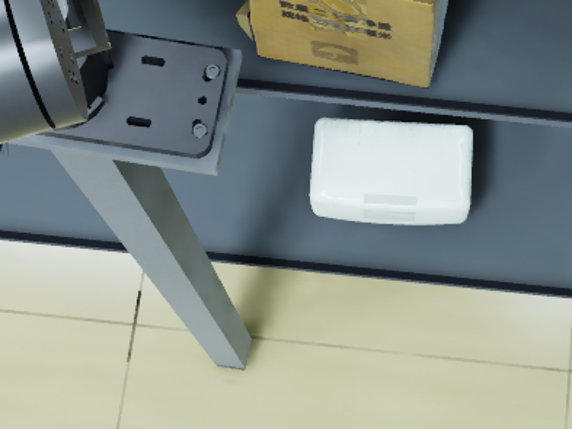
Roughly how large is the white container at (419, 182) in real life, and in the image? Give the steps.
Physical span ~ 19.5 cm
Edge pixels: (311, 168), (471, 177)
Apparent span = sqrt((471 - 311)**2 + (177 - 168)**2) = 160 px
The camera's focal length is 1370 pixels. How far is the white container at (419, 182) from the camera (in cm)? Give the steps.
Distance from the camera = focal length * physical span / apparent span = 1370 * 19.5 / 160 = 167.0 cm
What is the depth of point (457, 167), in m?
1.682
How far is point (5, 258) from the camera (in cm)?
191.1
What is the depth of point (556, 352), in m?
1.906
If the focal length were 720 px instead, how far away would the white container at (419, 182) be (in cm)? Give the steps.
Distance from the camera = focal length * physical span / apparent span = 720 * 19.5 / 160 = 87.8 cm
